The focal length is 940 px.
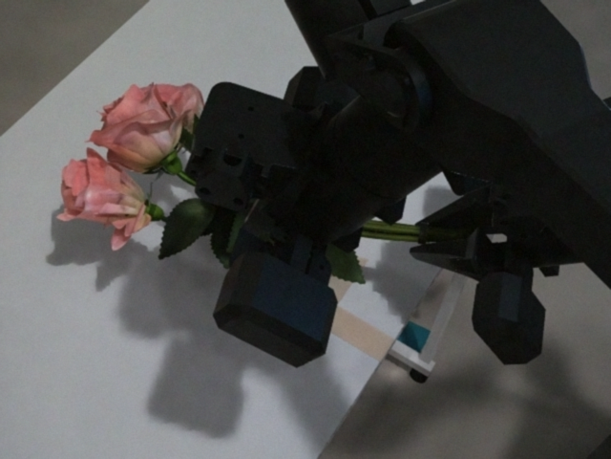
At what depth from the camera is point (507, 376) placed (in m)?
1.585

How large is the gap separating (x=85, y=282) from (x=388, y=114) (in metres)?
0.430

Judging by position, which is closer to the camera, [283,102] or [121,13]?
[283,102]

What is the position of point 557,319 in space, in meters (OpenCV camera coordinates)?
(0.441, 0.158, 1.654)

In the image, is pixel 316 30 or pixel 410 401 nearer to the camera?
pixel 316 30

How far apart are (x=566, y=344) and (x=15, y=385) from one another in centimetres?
113.3

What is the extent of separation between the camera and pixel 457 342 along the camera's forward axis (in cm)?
161.1

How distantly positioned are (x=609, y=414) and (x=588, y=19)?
93.3 cm

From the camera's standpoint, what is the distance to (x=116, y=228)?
0.674 metres

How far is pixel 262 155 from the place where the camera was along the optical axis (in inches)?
19.53

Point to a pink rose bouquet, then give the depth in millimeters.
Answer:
[141,132], 676 millimeters

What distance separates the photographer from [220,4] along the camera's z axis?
962 millimetres

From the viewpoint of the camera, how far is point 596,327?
5.422 ft

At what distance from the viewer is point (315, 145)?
1.635 ft

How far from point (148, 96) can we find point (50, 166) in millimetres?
190

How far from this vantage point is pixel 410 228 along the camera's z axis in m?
0.703

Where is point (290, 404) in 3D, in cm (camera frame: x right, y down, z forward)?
(-1.1, 13.5, 73.2)
